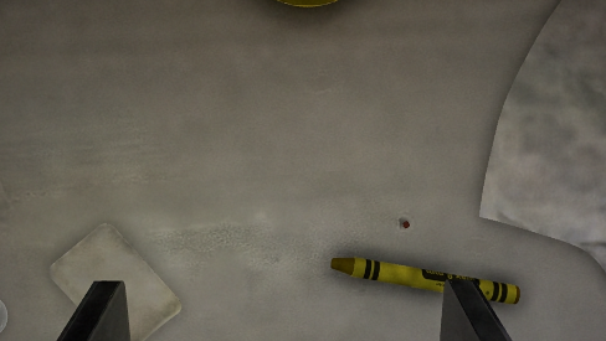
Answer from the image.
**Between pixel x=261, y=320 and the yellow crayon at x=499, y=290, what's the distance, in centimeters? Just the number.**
11.1

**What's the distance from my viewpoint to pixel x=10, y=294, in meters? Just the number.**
0.310

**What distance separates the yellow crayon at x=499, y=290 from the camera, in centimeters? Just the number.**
31.0

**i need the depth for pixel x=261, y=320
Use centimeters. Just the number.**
31.6

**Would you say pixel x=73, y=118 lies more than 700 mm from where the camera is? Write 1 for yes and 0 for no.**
0

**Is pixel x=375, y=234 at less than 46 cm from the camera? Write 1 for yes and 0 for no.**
1

